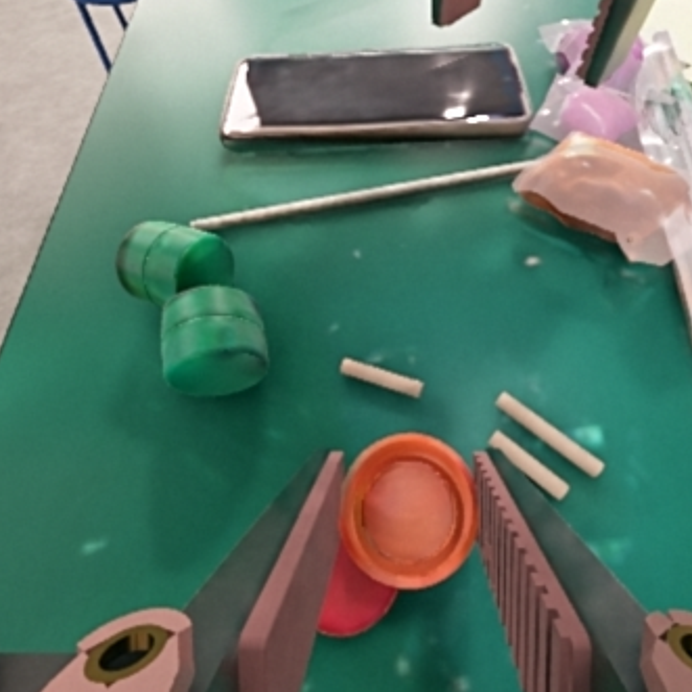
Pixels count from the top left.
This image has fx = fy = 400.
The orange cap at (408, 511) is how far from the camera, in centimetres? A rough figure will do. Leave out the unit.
11
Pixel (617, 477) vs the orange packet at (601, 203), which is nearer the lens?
pixel (617, 477)
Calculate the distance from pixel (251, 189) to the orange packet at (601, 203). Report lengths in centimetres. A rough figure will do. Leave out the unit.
16
